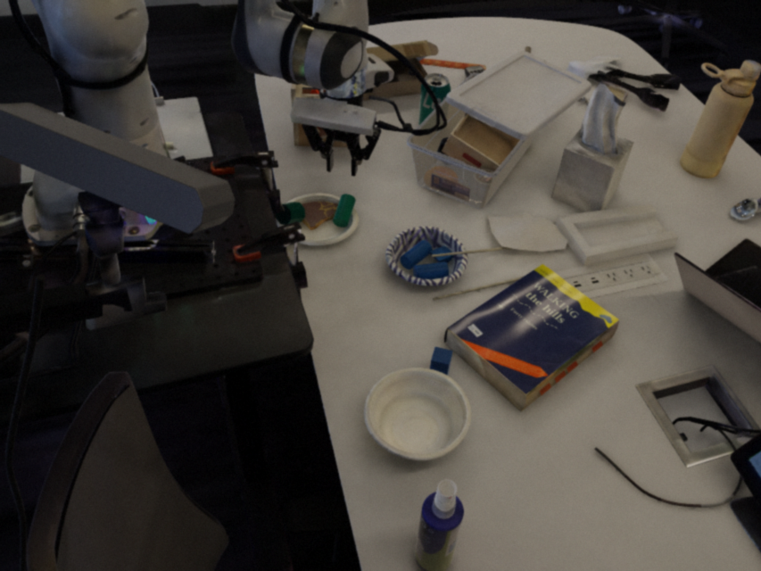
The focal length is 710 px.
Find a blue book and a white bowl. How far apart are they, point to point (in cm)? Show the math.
Blue book: at (502, 342), depth ≈ 116.7 cm
White bowl: at (412, 430), depth ≈ 108.0 cm
Gap across the image ≈ 19.0 cm
Depth gap = 116.7 - 108.0 = 8.7 cm
Distance = √(gap across the image² + depth gap²) = √(19.0² + 8.7²) = 20.9 cm
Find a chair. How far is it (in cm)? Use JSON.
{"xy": [144, 504], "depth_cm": 88.1}
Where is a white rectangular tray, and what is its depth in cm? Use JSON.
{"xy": [608, 240], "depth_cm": 142.5}
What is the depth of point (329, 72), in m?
1.03
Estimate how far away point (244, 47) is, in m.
1.04
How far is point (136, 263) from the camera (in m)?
1.05
